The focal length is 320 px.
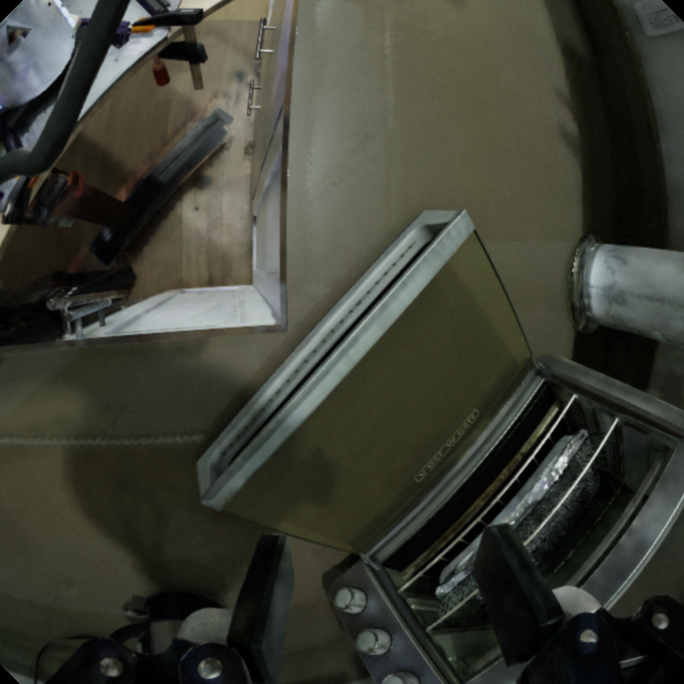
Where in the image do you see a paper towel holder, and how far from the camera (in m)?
(585, 326), 0.424 m

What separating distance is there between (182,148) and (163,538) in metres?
1.110

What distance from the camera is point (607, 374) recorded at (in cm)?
50.0

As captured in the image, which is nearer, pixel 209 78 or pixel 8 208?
pixel 8 208

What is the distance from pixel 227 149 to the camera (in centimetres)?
98.0

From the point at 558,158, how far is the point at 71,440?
2.326 feet

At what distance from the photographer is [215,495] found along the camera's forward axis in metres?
0.233

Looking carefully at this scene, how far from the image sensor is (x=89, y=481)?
250mm

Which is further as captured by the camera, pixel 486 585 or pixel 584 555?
pixel 584 555

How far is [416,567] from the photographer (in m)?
0.345

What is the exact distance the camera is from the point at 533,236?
0.359m

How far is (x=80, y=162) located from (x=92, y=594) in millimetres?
1315

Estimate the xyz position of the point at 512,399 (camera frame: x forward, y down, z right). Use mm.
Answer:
(363, 72, 214)

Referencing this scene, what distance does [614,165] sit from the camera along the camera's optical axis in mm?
405

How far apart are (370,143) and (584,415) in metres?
0.412

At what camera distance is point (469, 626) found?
298 mm

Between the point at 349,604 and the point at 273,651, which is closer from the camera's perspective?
the point at 273,651

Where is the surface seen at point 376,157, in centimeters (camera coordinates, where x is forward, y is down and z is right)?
(27.4, -17.7, 3.3)
